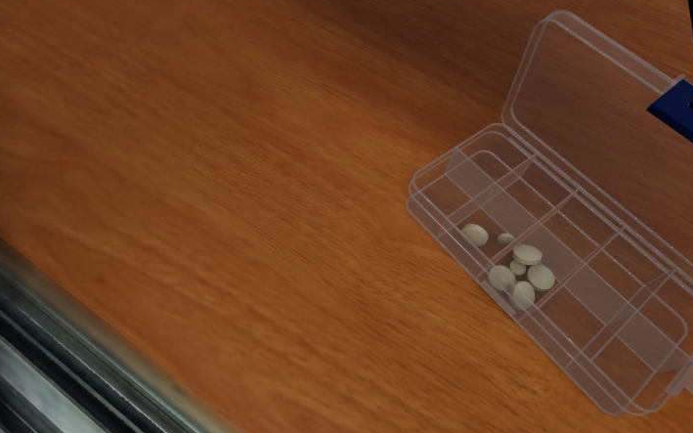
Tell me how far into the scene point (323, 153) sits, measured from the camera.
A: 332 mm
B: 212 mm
B
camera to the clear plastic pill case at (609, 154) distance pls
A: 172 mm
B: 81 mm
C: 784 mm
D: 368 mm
A
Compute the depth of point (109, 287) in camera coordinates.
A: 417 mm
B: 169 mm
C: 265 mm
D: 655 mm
B
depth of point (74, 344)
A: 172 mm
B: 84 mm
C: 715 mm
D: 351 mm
A
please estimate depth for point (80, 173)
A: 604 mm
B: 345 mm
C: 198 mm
C
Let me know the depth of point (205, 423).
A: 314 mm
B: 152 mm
B
